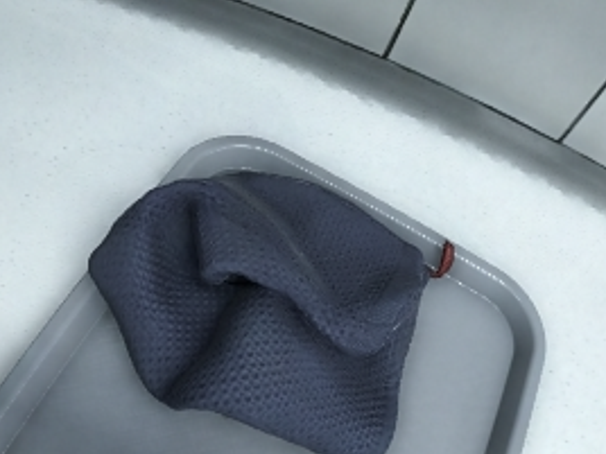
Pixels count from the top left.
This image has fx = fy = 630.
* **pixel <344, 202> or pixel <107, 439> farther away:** pixel <344, 202>
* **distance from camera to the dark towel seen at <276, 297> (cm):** 37
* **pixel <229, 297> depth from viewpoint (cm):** 38
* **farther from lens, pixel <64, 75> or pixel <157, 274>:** pixel <64, 75>
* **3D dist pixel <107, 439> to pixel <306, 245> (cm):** 18
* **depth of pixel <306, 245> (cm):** 42
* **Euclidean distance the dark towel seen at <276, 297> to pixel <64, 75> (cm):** 28
